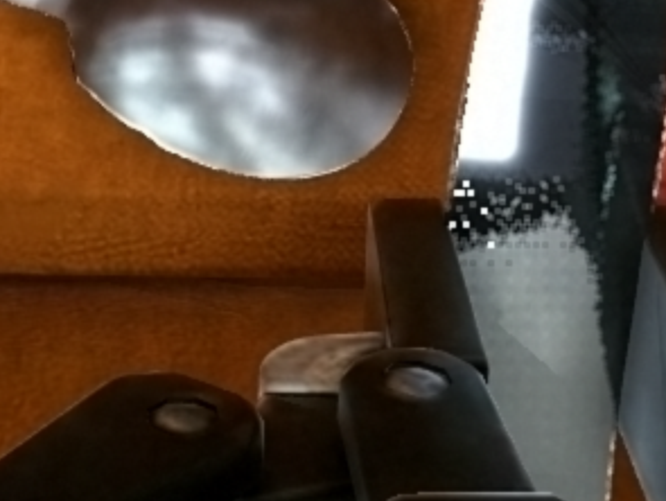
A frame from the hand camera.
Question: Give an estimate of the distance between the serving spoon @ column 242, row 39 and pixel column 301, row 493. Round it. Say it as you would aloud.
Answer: twenty-seven centimetres

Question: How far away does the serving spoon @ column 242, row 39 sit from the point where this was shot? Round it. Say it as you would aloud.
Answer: thirty-eight centimetres

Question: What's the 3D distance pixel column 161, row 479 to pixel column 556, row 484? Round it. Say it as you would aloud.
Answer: seven centimetres

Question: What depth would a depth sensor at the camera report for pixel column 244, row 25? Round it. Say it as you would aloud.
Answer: thirty-eight centimetres

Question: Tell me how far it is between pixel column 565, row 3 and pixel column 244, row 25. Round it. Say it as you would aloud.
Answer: twenty-four centimetres

